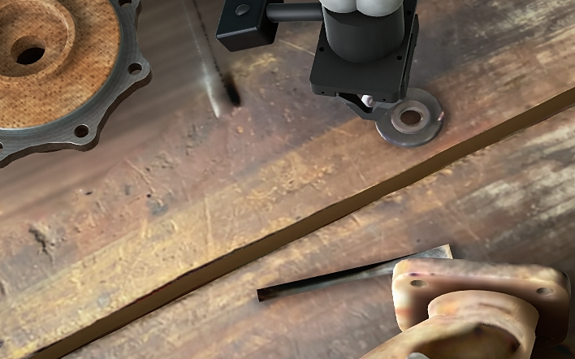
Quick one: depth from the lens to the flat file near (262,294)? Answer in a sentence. The z-distance from the camera to the flat file near (262,294) is 1056 mm.
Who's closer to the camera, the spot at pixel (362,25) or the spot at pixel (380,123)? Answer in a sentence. The spot at pixel (362,25) and the spot at pixel (380,123) differ in depth, and the closer of them is the spot at pixel (362,25).
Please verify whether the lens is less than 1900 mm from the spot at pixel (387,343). yes
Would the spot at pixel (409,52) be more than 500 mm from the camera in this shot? yes
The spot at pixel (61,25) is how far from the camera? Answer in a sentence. The spot at pixel (61,25) sits 1113 mm from the camera.
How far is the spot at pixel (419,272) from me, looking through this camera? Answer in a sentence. The distance between the camera and the spot at pixel (419,272) comes out to 926 mm.
